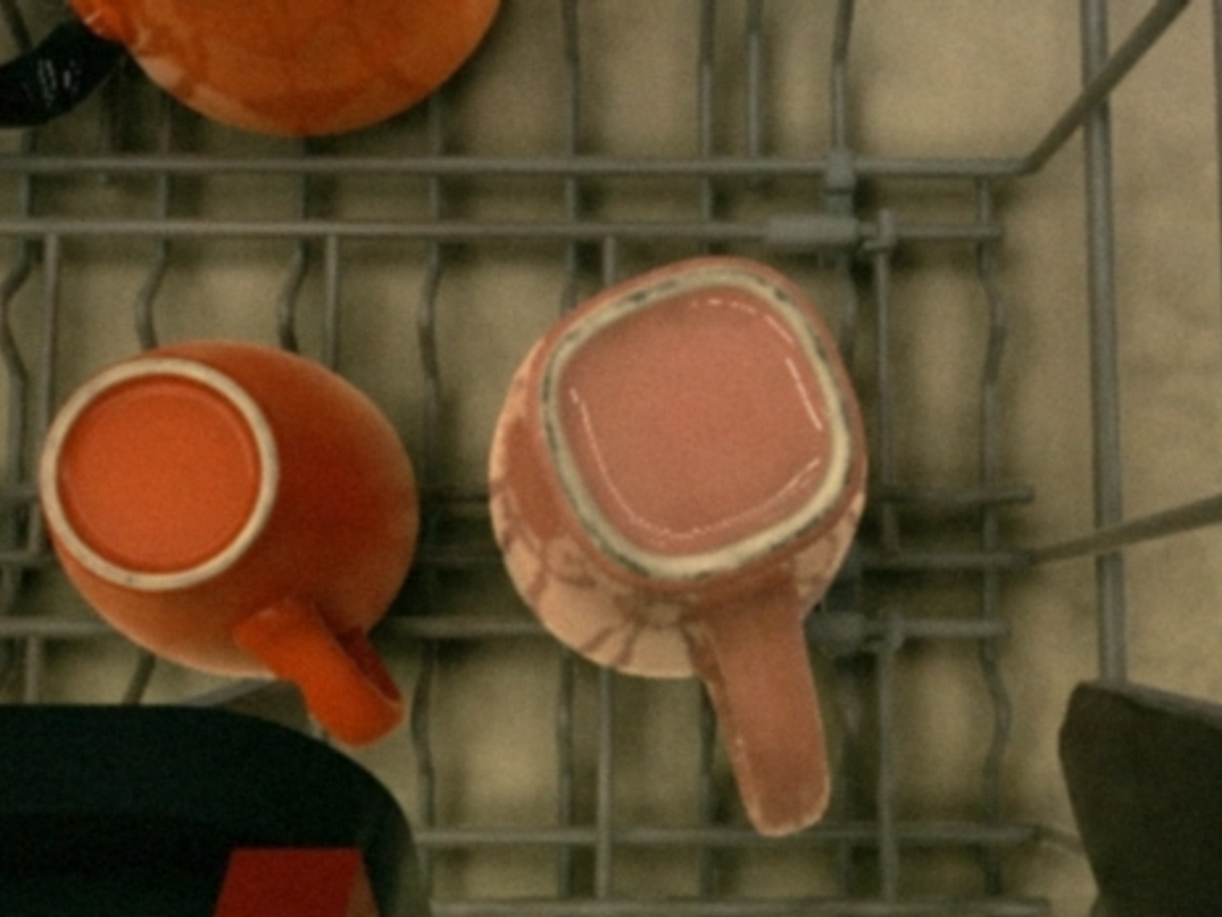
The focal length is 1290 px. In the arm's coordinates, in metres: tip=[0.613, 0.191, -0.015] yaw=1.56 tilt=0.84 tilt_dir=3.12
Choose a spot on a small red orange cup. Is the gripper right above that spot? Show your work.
Small red orange cup: at (143, 504)
Spot straight below the gripper: (672, 663)
Offset right in the image: about -0.086 m
Offset up in the image: about 0.025 m
Image right, in the arm's axes = (cos(yaw), sin(yaw)) = (cos(1.56), sin(1.56)) = (0.011, 1.000)
Image up, in the arm's axes = (-sin(yaw), cos(yaw)) = (-1.000, 0.011)
Move = offset right * image right + offset up * image up = -0.086 * (0.011, 1.000) + 0.025 * (-1.000, 0.011) = (-0.026, -0.086) m
Target = tip + move = (0.613, 0.191) + (-0.026, -0.086) = (0.587, 0.105) m
Distance to move = sqrt((-0.026)^2 + (-0.086)^2) = 0.090 m
Lined up (within 0.02 m)? 0.090 >= 0.02, so no
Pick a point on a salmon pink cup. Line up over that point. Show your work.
Salmon pink cup: at (709, 552)
Spot straight below the gripper: (672, 663)
Offset right in the image: about 0.004 m
Offset up in the image: about 0.015 m
Image right, in the arm's axes = (cos(yaw), sin(yaw)) = (cos(1.56), sin(1.56)) = (0.011, 1.000)
Image up, in the arm's axes = (-sin(yaw), cos(yaw)) = (-1.000, 0.011)
Move = offset right * image right + offset up * image up = 0.004 * (0.011, 1.000) + 0.015 * (-1.000, 0.011) = (-0.015, 0.004) m
Target = tip + move = (0.613, 0.191) + (-0.015, 0.004) = (0.598, 0.195) m
Distance to move = sqrt((-0.015)^2 + 0.004^2) = 0.016 m
Already lined up (within 0.02 m)? 0.016 < 0.02, so yes
